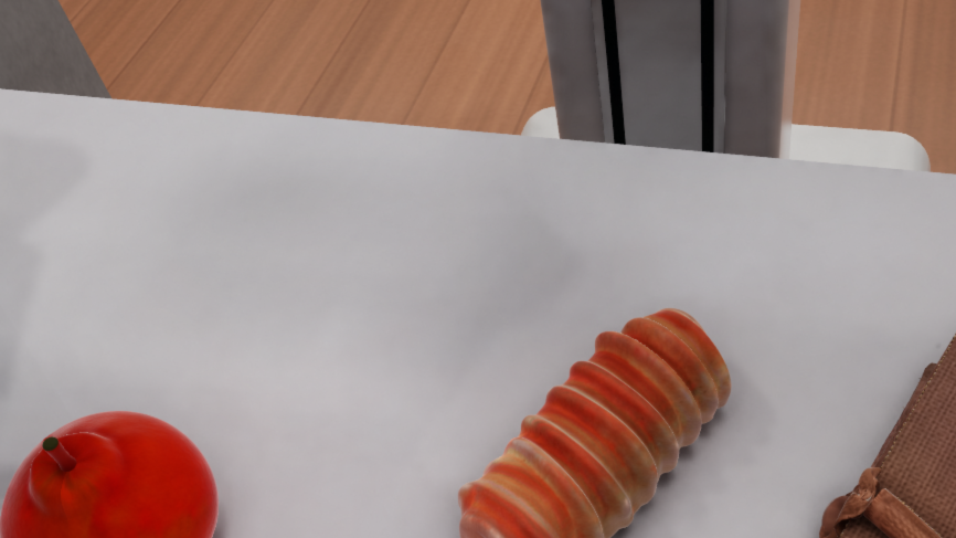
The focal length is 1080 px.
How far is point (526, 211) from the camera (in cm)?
59.9
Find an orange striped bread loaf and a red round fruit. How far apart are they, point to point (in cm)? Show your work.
Orange striped bread loaf: at (625, 393), depth ≈ 45.0 cm
Red round fruit: at (85, 483), depth ≈ 41.2 cm
Gap across the image ≈ 21.1 cm
Depth gap = 45.0 - 41.2 = 3.8 cm
Straight-line distance = √(gap across the image² + depth gap²) = √(21.1² + 3.8²) = 21.4 cm
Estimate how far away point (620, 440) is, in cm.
44.2
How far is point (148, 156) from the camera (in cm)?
66.7
